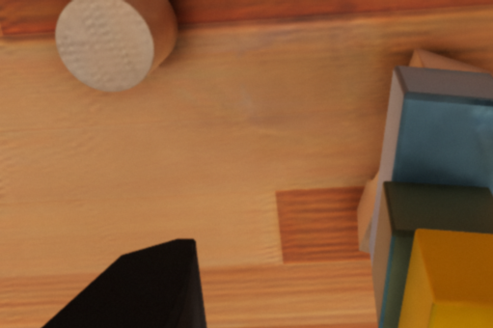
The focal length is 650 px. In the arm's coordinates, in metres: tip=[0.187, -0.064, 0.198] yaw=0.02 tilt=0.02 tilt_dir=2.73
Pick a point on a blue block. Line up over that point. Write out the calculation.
Blue block: at (447, 115)
Where the gripper would land: (357, 77)
Error right in the image ≈ 0.021 m
Error up in the image ≈ 0.006 m (measured in the arm's xy plane; from this camera angle, the point appears below the landing spot)
Image right, in the arm's axes = (cos(yaw), sin(yaw)) = (cos(0.02), sin(0.02)) = (1.000, 0.020)
Image up, in the arm's axes = (-sin(yaw), cos(yaw)) = (-0.020, 1.000)
Move = error right * image right + error up * image up = 0.021 * (1.000, 0.020) + 0.006 * (-0.020, 1.000) = (0.021, 0.006) m
New position = tip + move = (0.187, -0.064) + (0.021, 0.006) = (0.208, -0.058) m
Length of the move = sqrt(0.021^2 + 0.006^2) = 0.022 m
Lined up already (within 0.02 m)? 0.022 >= 0.02, so no
